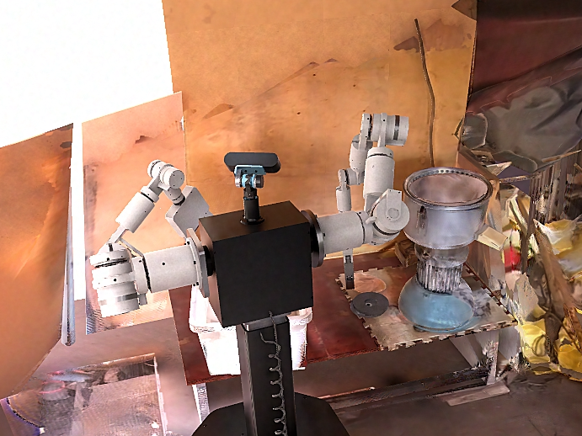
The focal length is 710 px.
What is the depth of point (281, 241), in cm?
197.5
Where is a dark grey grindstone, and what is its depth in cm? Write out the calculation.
Pixel: (380, 307)
Endpoints: (353, 303), (388, 303)
Apparent size = 388 - 353 = 35 px
True size ≈ 14.7 cm
Distance from the camera = focal length * true size / apparent size = 710 * 14.7 / 35 = 298.2 cm
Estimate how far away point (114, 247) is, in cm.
206.1
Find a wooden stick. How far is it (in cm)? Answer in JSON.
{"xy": [579, 335], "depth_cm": 303.3}
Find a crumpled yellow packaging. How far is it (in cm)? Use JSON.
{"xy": [568, 363], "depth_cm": 302.8}
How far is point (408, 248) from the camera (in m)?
3.23
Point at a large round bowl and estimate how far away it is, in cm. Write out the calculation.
Pixel: (434, 192)
Endpoints: (409, 189), (487, 189)
Apparent size = 487 - 409 = 78 px
True size ≈ 28.3 cm
Distance from the camera = focal length * true size / apparent size = 710 * 28.3 / 78 = 257.6 cm
